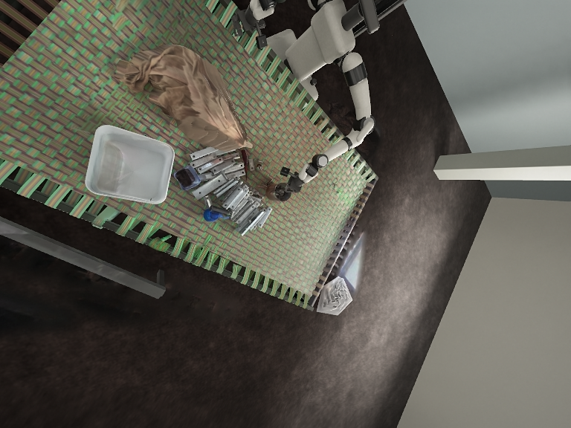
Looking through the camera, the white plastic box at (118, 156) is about 90.4 cm away.
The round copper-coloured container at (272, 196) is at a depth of 125.9 cm.
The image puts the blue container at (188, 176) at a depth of 106.1 cm.
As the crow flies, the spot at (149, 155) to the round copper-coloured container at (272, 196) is 63.1 cm.
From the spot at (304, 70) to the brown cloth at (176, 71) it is 65.4 cm.
